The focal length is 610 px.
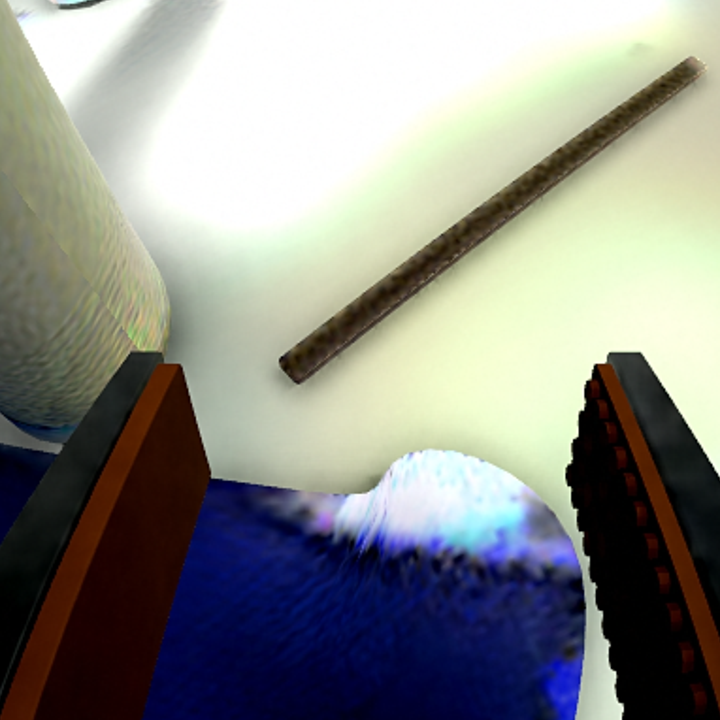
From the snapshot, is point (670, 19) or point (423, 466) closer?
point (423, 466)

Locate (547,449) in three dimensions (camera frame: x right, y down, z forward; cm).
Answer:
(5.2, 2.5, 16.3)

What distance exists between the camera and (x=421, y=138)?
20.8 centimetres

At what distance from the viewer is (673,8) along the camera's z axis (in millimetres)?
230

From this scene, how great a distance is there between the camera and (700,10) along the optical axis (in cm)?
22.9

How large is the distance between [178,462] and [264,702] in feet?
0.296

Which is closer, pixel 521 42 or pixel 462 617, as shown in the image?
pixel 462 617

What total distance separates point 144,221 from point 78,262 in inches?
3.47

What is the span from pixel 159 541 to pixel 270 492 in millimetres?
81

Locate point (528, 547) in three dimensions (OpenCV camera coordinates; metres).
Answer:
(0.041, 0.047, 0.142)

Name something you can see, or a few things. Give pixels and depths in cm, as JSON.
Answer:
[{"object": "blue fabric strip", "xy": [336, 671], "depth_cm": 13.3}, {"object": "thin brown stick", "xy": [398, 293], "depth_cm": 18.0}]

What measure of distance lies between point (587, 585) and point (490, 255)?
4.08 inches

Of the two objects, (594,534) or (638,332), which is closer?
(594,534)

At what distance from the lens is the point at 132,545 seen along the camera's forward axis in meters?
0.058

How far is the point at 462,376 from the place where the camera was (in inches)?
6.83

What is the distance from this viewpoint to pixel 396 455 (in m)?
0.167

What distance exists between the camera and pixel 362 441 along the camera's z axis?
0.169 meters

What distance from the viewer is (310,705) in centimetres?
13.0
